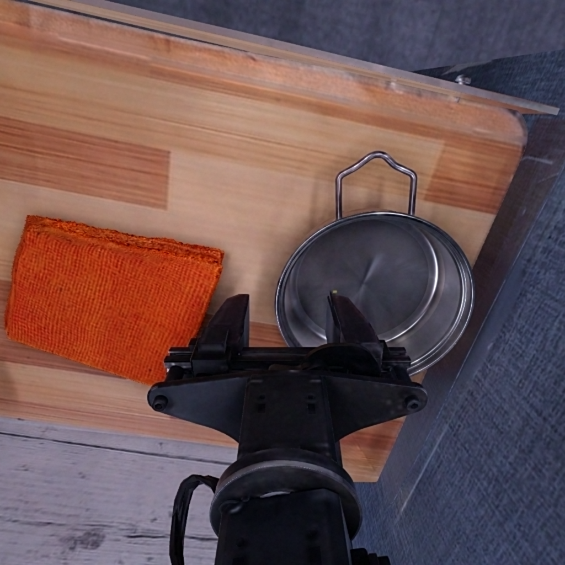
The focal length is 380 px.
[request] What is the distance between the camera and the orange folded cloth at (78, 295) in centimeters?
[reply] Roughly 21.6 centimetres from the viewpoint.
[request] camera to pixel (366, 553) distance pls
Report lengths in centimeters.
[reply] Around 8.9 centimetres.
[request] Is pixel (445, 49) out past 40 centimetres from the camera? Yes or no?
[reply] Yes.
